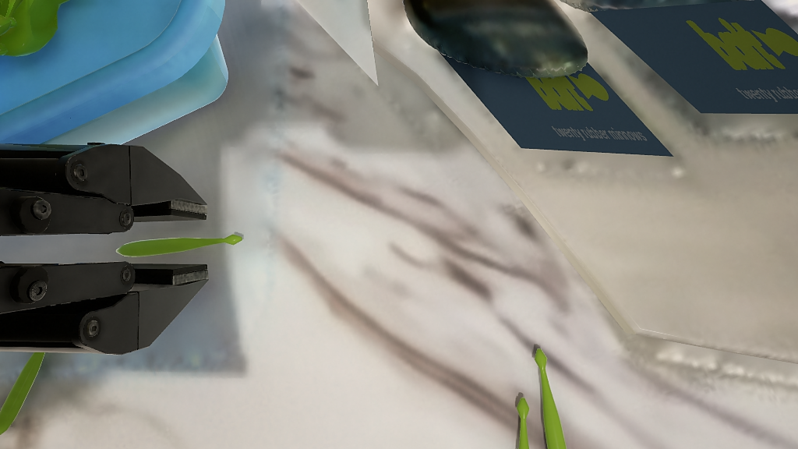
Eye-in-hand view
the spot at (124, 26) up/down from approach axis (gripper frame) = up 8.2 centimeters
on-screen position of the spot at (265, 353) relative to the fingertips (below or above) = below
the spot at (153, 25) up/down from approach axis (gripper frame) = up 8.3 centimeters
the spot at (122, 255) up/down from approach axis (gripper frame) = down 0.4 centimeters
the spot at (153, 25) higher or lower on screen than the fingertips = higher
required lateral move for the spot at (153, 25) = left
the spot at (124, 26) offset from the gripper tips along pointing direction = 1.8 centimeters
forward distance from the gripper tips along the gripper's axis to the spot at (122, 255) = 0.5 centimeters
